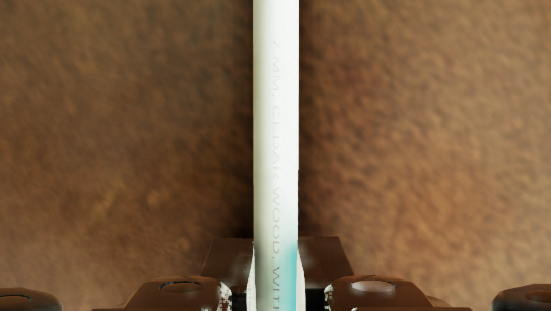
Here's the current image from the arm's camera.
### distance camera the surface at [19, 27]
Give it in mm. Answer in JSON.
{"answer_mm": 144}

### Let me know the depth of the surface at [76, 136]. Give it in mm. Answer in JSON.
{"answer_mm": 146}

### For the log: distance between the surface at [485, 119] and the surface at [245, 168] in mm? Answer in JSON.
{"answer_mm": 43}

### Could you estimate how far the surface at [63, 96] is from the camera in mm? Answer in JSON.
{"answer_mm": 145}

### depth of the surface at [245, 168]
Give it in mm. Answer in JSON.
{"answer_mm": 147}

### Report the point-to-point distance between the surface at [76, 136] and the surface at [72, 85]. Give it in mm. Answer in JSON.
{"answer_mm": 9}

